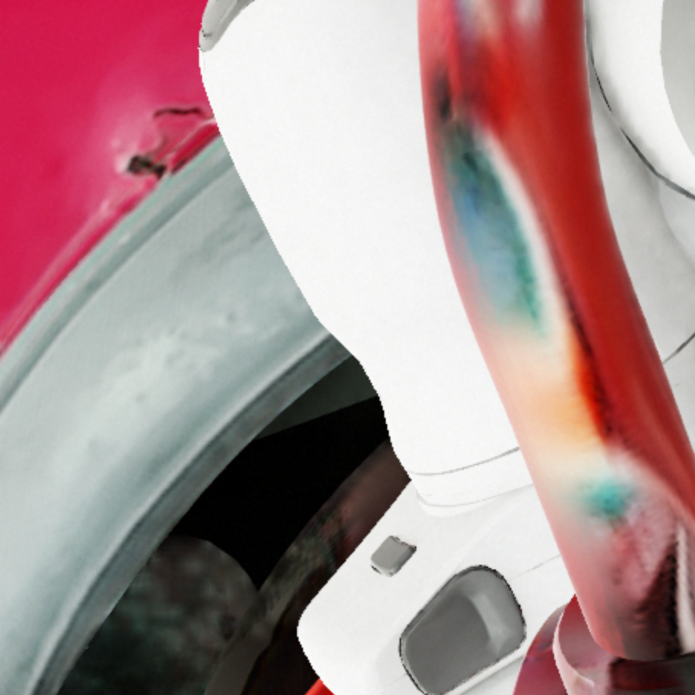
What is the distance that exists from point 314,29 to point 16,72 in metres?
0.454

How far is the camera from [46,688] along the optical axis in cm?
120.6

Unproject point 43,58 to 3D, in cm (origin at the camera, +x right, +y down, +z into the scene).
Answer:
(-11.0, -10.5, 116.6)

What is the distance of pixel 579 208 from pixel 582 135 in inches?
0.46

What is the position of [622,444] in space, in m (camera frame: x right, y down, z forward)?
(0.044, 0.015, 0.509)

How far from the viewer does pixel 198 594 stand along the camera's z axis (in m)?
1.646

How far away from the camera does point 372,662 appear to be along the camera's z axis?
0.749 meters

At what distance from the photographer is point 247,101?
2.440ft

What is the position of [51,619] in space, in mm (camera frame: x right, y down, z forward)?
(-111, 102, 1196)

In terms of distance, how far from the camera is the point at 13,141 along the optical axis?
1.180m

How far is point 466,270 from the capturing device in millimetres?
499

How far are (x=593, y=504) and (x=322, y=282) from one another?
0.823ft

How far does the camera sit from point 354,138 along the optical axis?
732mm

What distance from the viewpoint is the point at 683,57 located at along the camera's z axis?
68.7 cm

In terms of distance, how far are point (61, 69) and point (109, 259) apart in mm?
74

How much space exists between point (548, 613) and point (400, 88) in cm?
13.0

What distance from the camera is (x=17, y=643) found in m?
1.205
